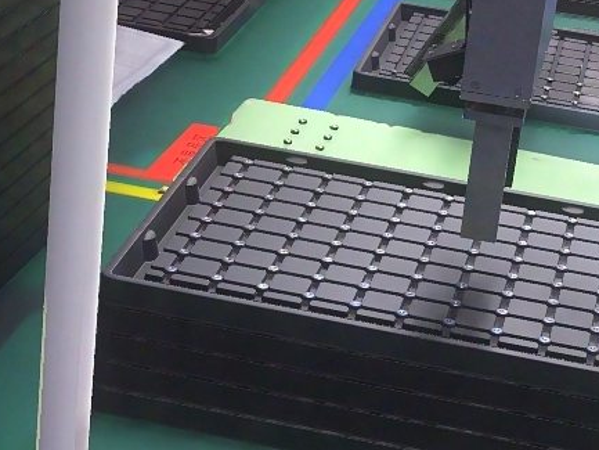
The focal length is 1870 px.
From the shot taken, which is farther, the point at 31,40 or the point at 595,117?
the point at 595,117

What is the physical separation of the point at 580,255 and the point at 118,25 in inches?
30.95

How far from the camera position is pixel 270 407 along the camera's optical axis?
1.251 m

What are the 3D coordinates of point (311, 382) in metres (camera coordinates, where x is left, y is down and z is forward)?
(-0.008, 0.104, 1.238)

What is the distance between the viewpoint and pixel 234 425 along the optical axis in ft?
4.135

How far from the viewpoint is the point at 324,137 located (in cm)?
180.9

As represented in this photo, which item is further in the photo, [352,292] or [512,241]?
[512,241]

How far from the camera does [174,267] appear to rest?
4.174 ft

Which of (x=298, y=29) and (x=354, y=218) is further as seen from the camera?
(x=298, y=29)

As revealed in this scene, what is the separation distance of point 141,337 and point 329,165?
294mm

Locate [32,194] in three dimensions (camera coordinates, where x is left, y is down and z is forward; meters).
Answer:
(0.209, -0.024, 1.467)

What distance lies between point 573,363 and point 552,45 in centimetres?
98.2

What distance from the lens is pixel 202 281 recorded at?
4.139 ft

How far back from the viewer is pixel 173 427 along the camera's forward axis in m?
1.270

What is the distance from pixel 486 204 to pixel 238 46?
892mm

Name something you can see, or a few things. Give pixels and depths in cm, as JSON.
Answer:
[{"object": "black tray", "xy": [569, 64], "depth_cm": 206.7}]

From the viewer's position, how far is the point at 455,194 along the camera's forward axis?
1.471 m

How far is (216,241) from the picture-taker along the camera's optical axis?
1329 millimetres
